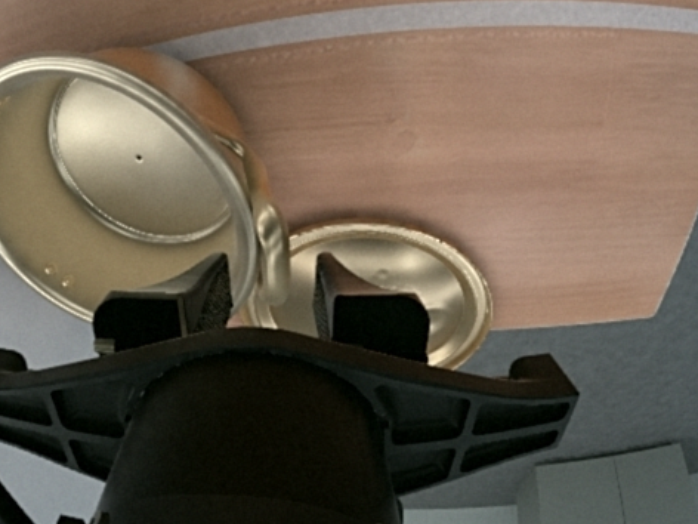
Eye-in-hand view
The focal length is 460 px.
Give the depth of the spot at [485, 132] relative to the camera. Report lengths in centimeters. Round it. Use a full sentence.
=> From the viewpoint of this photo, the spot at [485, 132] is 22 cm away.
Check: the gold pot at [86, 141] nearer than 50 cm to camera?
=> Yep.
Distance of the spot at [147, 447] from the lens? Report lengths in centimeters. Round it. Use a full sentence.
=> The spot at [147, 447] is at a depth of 7 cm.
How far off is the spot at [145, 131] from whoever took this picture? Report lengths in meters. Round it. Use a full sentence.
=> The distance from the camera to the spot at [145, 131] is 0.22 m.
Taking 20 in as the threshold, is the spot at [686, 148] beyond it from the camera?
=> Nope.
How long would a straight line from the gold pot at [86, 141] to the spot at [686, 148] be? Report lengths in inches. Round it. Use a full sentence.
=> Measured point to point, the gold pot at [86, 141] and the spot at [686, 148] are 13 in apart.
